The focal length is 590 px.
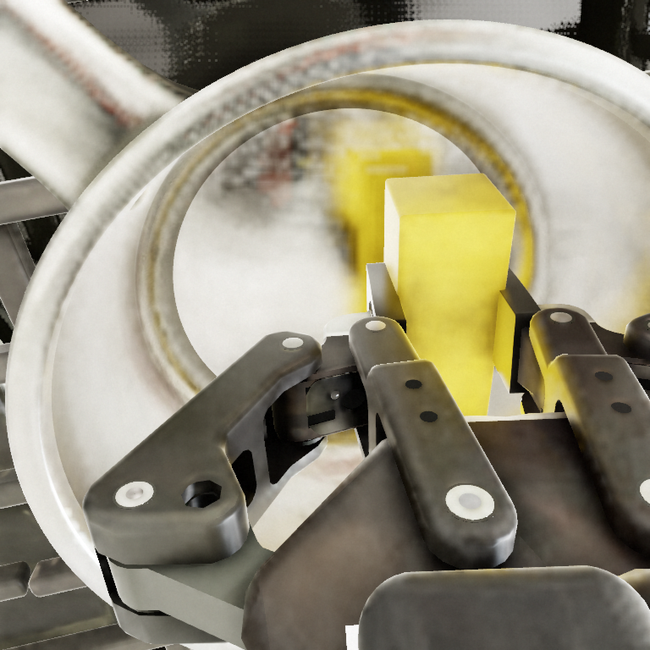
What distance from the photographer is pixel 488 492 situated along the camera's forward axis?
76mm

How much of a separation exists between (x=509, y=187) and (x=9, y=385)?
146 mm

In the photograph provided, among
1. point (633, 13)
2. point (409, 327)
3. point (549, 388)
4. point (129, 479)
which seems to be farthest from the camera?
point (633, 13)

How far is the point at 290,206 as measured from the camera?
174 mm

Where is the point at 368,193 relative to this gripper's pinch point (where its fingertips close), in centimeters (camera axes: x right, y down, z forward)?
(-1.9, -3.0, 0.3)

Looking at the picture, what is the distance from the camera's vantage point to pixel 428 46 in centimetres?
8.5

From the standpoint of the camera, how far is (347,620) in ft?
0.224

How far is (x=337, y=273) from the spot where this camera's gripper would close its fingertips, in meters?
0.032

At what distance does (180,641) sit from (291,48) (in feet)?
0.298

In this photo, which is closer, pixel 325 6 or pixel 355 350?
pixel 355 350

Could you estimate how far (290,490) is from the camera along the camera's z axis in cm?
19.4

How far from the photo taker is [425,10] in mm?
214

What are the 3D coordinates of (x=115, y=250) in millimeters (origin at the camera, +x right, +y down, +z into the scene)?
(-47, -16, 131)

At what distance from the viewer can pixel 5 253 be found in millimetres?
173

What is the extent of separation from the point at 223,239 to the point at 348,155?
0.145 feet

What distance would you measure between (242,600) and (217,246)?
0.117 m

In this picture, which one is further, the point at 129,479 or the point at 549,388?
the point at 549,388

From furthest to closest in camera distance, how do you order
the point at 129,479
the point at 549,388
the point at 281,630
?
the point at 549,388
the point at 129,479
the point at 281,630

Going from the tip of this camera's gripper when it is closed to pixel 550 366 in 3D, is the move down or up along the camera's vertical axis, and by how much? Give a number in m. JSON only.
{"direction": "down", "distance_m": 0.017}

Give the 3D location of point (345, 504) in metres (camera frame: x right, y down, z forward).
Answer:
(0.003, 0.026, 0.085)

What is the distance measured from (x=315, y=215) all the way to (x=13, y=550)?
0.220 meters

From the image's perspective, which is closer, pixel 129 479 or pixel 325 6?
pixel 129 479

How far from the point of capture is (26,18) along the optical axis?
76mm

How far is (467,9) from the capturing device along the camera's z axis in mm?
216

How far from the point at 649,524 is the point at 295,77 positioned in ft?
0.247

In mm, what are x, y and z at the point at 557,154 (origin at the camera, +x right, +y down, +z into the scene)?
(57, -42, 145)

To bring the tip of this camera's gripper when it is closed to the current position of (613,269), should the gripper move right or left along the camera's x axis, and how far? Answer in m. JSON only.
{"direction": "right", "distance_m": 0.044}
